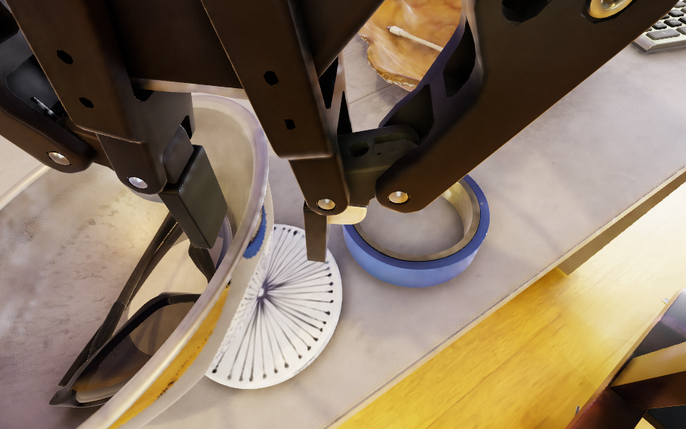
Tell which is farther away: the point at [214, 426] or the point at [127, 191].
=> The point at [127, 191], I'd say.
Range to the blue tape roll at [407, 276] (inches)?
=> It's roughly 7.1 inches from the lens.
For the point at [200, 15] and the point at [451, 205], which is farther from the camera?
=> the point at [451, 205]
